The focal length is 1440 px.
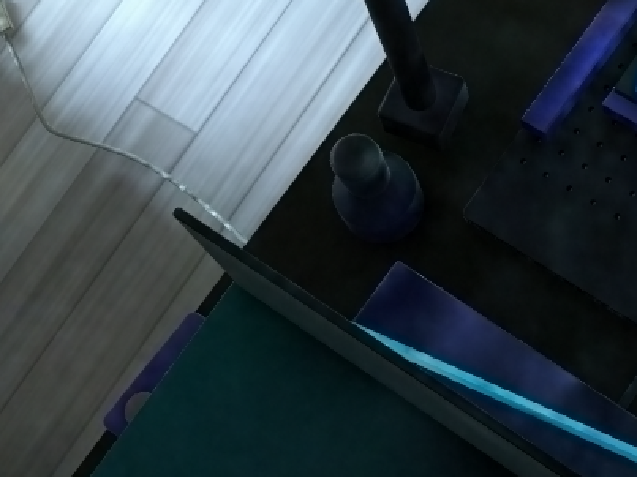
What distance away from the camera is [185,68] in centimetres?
225.2

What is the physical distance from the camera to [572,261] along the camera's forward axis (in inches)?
50.03

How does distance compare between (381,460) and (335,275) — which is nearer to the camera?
(381,460)

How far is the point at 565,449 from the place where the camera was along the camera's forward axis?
3.765 ft

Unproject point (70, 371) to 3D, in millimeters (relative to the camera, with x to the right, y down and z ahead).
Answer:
(-365, 196, 2133)

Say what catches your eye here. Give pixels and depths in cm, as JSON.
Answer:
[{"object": "dark bottle", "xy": [370, 177], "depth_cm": 121.7}, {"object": "teal flat panel", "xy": [226, 420], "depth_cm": 116.4}]

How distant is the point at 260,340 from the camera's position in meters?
1.179

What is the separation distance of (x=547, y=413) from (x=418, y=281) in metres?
0.168

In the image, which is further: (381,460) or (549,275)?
(549,275)

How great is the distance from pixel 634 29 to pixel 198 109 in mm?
1017

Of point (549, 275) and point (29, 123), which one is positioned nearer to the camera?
point (549, 275)

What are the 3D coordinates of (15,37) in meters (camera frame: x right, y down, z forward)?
(-0.491, -0.326, 2.340)

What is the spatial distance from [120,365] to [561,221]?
3.268 ft

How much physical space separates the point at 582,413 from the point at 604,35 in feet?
1.196

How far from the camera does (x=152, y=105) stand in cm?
224.5

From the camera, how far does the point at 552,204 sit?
1.291 m

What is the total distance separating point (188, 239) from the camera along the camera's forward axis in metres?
2.159

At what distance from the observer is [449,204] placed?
4.352 feet
